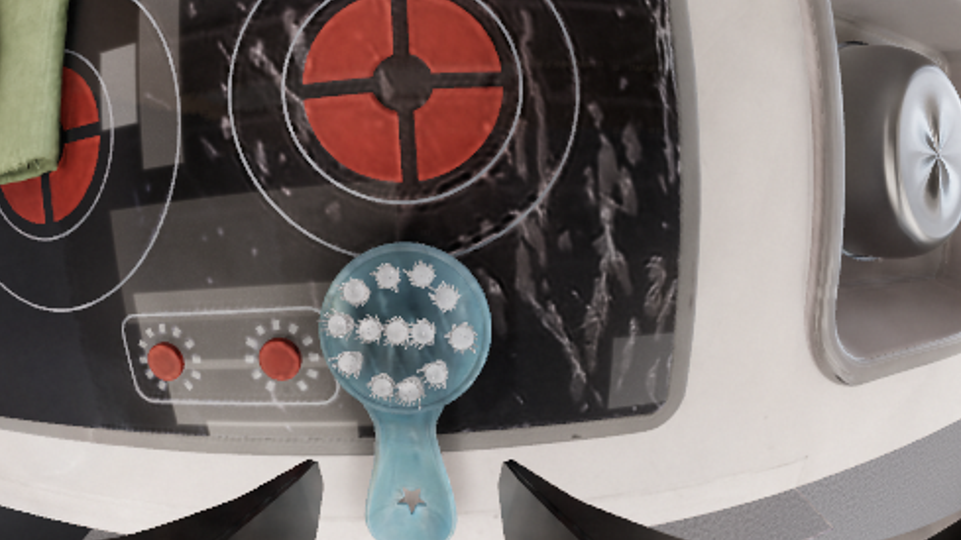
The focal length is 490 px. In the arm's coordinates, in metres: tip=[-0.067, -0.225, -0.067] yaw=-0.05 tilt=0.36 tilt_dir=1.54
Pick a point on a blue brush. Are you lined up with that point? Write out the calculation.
Blue brush: pixel (378, 326)
Going straight down, the gripper lands at: (411, 445)
Error right in the image: about -0.007 m
Error up in the image: about 0.040 m
Image right, in the arm's axes = (cos(yaw), sin(yaw)) = (cos(-0.05), sin(-0.05)) = (0.999, -0.050)
Image up, in the arm's axes = (-sin(yaw), cos(yaw)) = (0.050, 0.999)
Move = error right * image right + error up * image up = -0.007 * (0.999, -0.050) + 0.040 * (0.050, 0.999) = (-0.005, 0.040) m
New position = tip + move = (-0.067, -0.225) + (-0.005, 0.040) = (-0.072, -0.185) m
Distance to move = sqrt((-0.005)^2 + 0.040^2) = 0.040 m
Lined up (within 0.02 m)? 0.040 >= 0.02, so no
